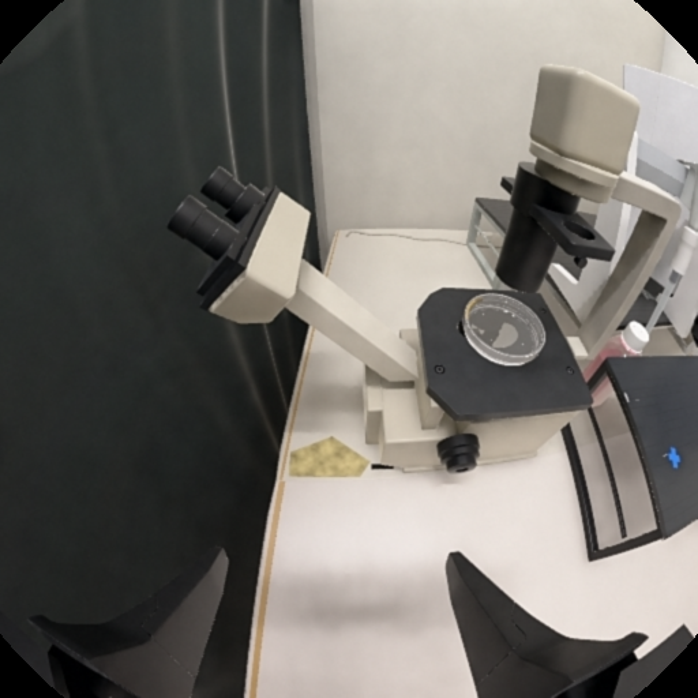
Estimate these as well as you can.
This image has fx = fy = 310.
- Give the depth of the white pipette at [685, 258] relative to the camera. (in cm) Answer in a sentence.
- From the viewpoint of this photo, the white pipette at [685, 258] is 22.3 cm away.
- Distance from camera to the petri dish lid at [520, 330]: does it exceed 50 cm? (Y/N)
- N
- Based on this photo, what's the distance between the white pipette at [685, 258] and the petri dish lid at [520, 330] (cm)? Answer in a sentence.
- Measured in 3D, the distance from the white pipette at [685, 258] to the petri dish lid at [520, 330] is 29.5 cm.
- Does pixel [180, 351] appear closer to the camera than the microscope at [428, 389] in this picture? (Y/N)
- N
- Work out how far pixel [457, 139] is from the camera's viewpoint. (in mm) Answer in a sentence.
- The estimated depth of pixel [457, 139] from the camera is 594 mm.
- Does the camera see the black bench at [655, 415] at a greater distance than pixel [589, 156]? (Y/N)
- Y
